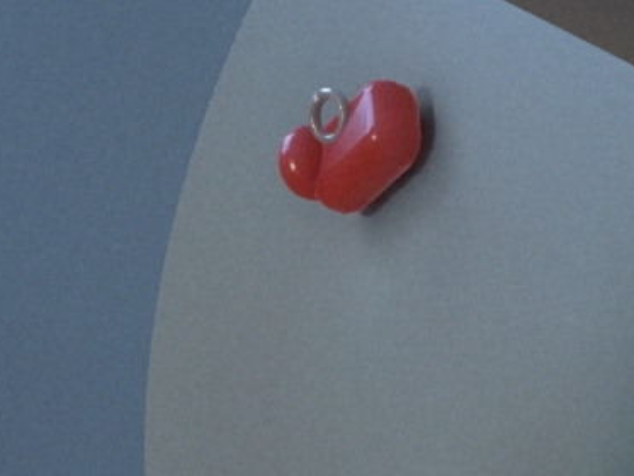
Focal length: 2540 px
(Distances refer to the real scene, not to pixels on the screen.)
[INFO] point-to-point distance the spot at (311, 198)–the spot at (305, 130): 12 mm.
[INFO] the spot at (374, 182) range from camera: 420 mm.
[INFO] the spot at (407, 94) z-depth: 419 mm.
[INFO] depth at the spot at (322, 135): 427 mm.
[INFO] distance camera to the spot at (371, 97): 418 mm.
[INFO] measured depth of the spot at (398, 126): 414 mm.
